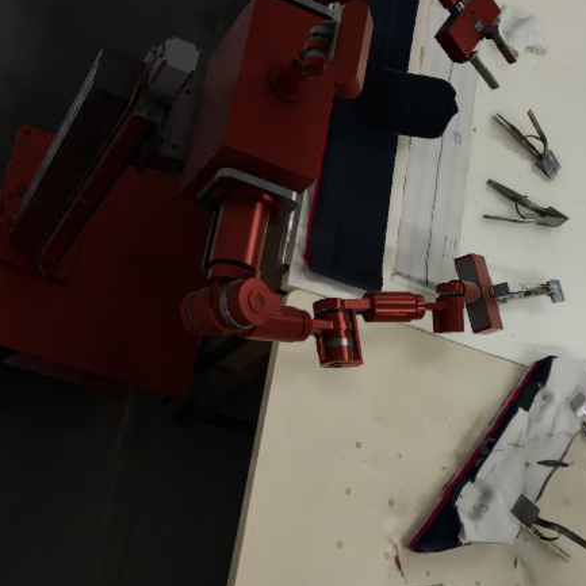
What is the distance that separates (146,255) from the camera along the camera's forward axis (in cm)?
267.4

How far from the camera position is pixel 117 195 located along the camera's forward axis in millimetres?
2688

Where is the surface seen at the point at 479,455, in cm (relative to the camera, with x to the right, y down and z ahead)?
(39.0, 33.9, 223.2)

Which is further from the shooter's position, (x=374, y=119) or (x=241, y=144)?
(x=374, y=119)

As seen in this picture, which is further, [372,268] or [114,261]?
[114,261]

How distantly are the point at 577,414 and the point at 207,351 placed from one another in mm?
935

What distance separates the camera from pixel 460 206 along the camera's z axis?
2.452 metres

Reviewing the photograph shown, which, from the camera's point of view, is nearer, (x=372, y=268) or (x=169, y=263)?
(x=372, y=268)

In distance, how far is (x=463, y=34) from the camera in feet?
7.492

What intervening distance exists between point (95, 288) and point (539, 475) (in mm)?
1127

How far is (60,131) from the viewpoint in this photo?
211.8cm

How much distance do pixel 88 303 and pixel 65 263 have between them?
0.367ft

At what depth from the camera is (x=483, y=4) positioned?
2329 mm

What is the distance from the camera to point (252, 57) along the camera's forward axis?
5.836 feet

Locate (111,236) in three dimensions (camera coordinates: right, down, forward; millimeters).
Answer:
(-451, -141, 2649)

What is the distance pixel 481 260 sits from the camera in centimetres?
227.1

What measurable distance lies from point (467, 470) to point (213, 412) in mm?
721
